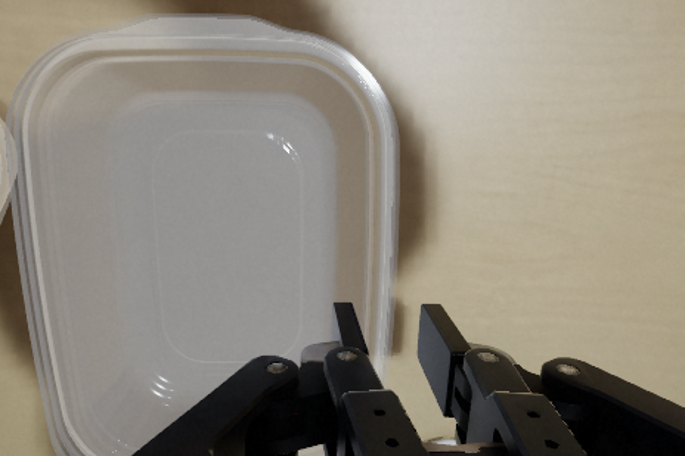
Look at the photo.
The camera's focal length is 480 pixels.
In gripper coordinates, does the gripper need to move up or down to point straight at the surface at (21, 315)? Down.
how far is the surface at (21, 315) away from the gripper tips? About 0.207 m.
